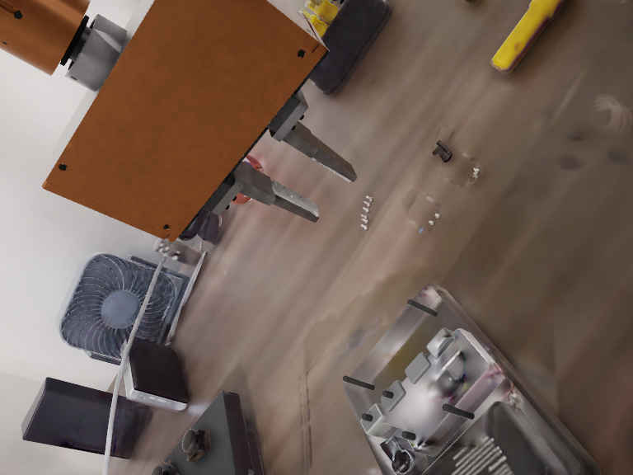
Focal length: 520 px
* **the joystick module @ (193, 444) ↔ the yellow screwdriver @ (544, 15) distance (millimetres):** 364
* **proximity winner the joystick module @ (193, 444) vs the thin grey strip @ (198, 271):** joystick module
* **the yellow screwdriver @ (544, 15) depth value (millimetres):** 308
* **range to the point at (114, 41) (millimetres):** 258
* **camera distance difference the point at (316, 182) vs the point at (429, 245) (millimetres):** 145
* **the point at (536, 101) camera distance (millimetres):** 300
